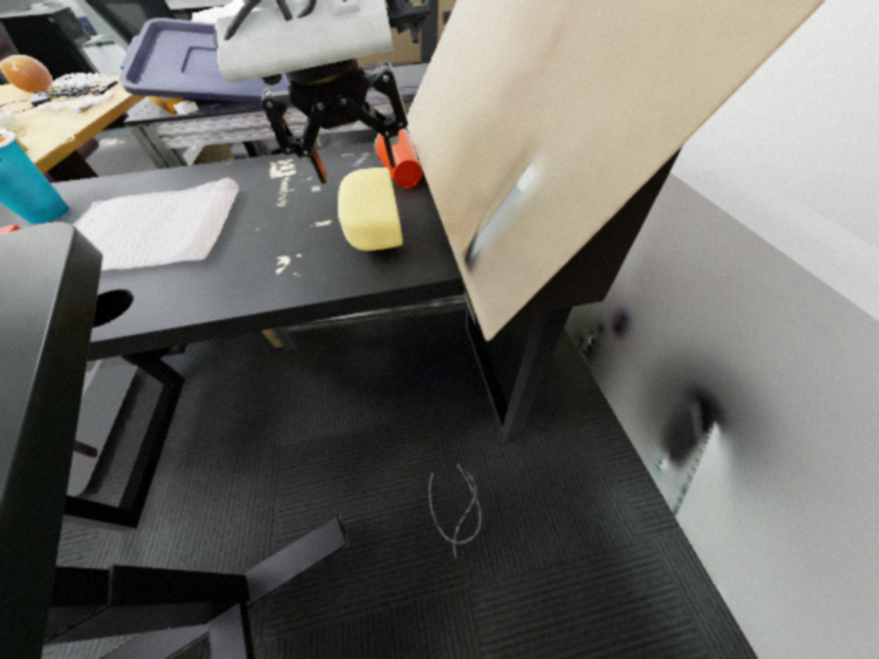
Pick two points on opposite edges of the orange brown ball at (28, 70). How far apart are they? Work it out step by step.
Real size ~ 10.3 cm
Opposite edges: (13, 86), (38, 62)
Size in the image = sqrt((38 - 13)**2 + (86 - 62)**2) = 35 px
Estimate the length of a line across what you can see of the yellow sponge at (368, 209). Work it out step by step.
Real size ~ 7.5 cm
Opposite edges: (339, 215), (395, 204)
Size in the image = sqrt((395 - 339)**2 + (215 - 204)**2) = 57 px
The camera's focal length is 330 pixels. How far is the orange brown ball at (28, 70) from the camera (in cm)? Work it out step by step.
Distance from the camera = focal length * real size / size in the image = 330 * 10.3 / 35 = 97.1 cm
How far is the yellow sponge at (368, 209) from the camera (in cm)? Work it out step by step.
Distance from the camera = focal length * real size / size in the image = 330 * 7.5 / 57 = 43.4 cm
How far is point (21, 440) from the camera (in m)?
0.138
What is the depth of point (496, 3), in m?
0.465
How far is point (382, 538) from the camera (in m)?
0.897
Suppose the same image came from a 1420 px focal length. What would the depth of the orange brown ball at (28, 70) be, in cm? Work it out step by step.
Distance from the camera = focal length * real size / size in the image = 1420 * 10.3 / 35 = 417.9 cm
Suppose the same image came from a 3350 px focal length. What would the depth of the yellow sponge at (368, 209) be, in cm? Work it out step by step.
Distance from the camera = focal length * real size / size in the image = 3350 * 7.5 / 57 = 440.8 cm
